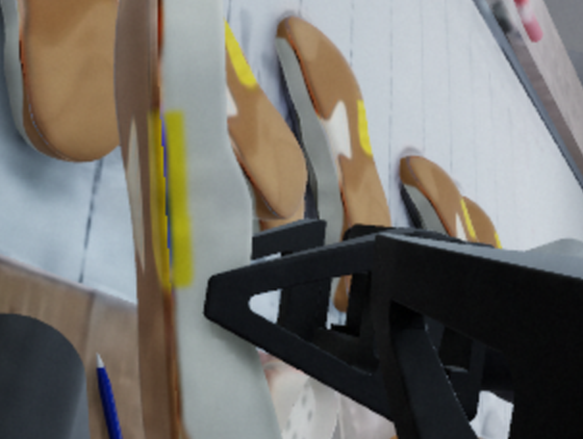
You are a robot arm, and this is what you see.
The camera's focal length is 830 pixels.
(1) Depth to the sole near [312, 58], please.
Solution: 83.4 cm.
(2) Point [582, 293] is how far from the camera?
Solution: 7.3 cm.
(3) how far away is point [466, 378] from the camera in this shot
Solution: 30.4 cm.
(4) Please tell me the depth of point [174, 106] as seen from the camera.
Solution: 26.8 cm.
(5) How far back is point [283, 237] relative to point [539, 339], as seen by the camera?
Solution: 28.7 cm.
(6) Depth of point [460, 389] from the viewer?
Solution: 30.3 cm.
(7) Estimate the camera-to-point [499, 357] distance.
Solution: 33.8 cm.
